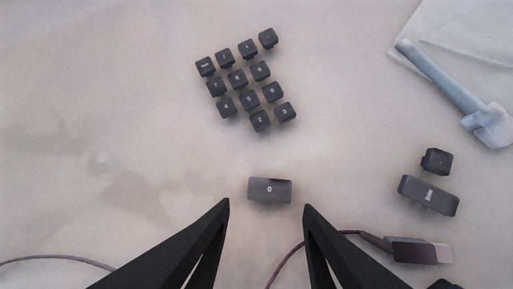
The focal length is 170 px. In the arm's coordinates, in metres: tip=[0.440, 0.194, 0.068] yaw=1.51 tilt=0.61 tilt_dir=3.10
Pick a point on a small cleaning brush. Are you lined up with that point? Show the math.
Small cleaning brush: at (487, 122)
Where the gripper would land if lowered straight down: (266, 200)
Error right in the image ≈ 0.172 m
Error up in the image ≈ 0.074 m
Image right, in the arm's axes = (cos(yaw), sin(yaw)) = (cos(1.51), sin(1.51)) = (0.061, 0.998)
Image up, in the arm's axes = (-sin(yaw), cos(yaw)) = (-0.998, 0.061)
Move = error right × image right + error up × image up = 0.172 × (0.061, 0.998) + 0.074 × (-0.998, 0.061) = (-0.063, 0.176) m
Target = tip + move = (0.440, 0.194) + (-0.063, 0.176) = (0.377, 0.370) m
Length of the move = √((-0.063)² + 0.176²) = 0.187 m
Lined up (within 0.02 m)? 0.187 ≥ 0.02, so no
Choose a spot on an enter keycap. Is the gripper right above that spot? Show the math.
Enter keycap: at (447, 203)
Where the gripper would land if lowered straight down: (266, 200)
Error right in the image ≈ 0.131 m
Error up in the image ≈ 0.010 m
Image right, in the arm's axes = (cos(yaw), sin(yaw)) = (cos(1.51), sin(1.51)) = (0.061, 0.998)
Image up, in the arm's axes = (-sin(yaw), cos(yaw)) = (-0.998, 0.061)
Move = error right × image right + error up × image up = 0.131 × (0.061, 0.998) + 0.010 × (-0.998, 0.061) = (-0.002, 0.131) m
Target = tip + move = (0.440, 0.194) + (-0.002, 0.131) = (0.438, 0.325) m
Length of the move = √((-0.002)² + 0.131²) = 0.131 m
Lined up (within 0.02 m)? 0.131 ≥ 0.02, so no
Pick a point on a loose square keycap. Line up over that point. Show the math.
Loose square keycap: at (440, 162)
Where the gripper would land if lowered straight down: (266, 200)
Error right in the image ≈ 0.129 m
Error up in the image ≈ 0.039 m
Image right, in the arm's axes = (cos(yaw), sin(yaw)) = (cos(1.51), sin(1.51)) = (0.061, 0.998)
Image up, in the arm's axes = (-sin(yaw), cos(yaw)) = (-0.998, 0.061)
Move = error right × image right + error up × image up = 0.129 × (0.061, 0.998) + 0.039 × (-0.998, 0.061) = (-0.031, 0.131) m
Target = tip + move = (0.440, 0.194) + (-0.031, 0.131) = (0.409, 0.325) m
Length of the move = √((-0.031)² + 0.131²) = 0.135 m
Lined up before moving (within 0.02 m)? 0.135 ≥ 0.02, so no
